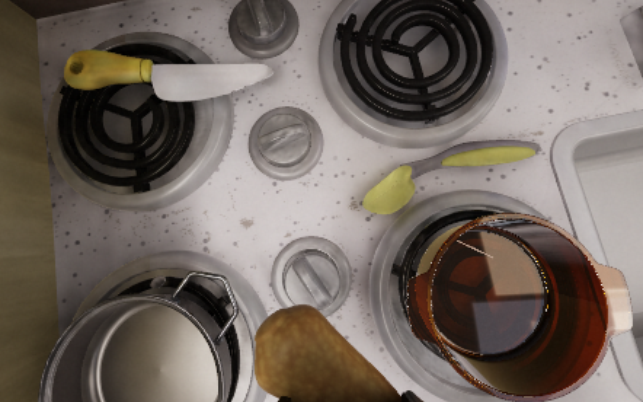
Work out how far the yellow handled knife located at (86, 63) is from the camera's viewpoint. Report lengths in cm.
~20.4cm.

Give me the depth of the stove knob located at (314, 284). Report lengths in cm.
~19.5cm.

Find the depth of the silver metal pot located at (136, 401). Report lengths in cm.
~19.3cm.

